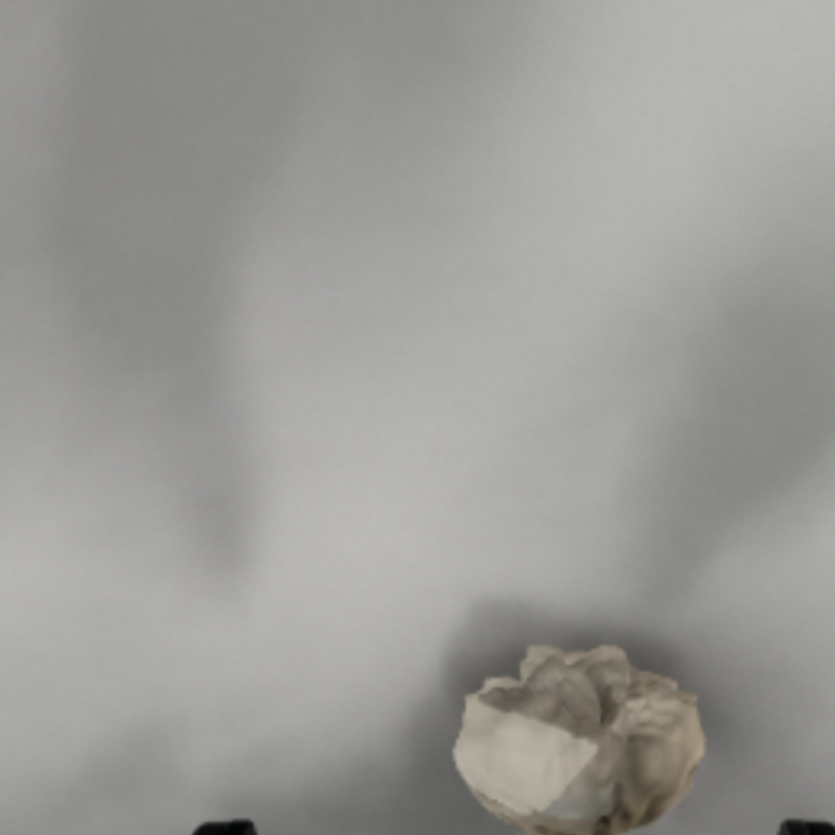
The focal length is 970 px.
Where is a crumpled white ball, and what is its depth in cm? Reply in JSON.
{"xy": [598, 724], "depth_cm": 15.2}
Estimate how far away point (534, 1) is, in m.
0.10
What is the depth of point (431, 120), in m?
0.10
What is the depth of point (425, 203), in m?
0.11
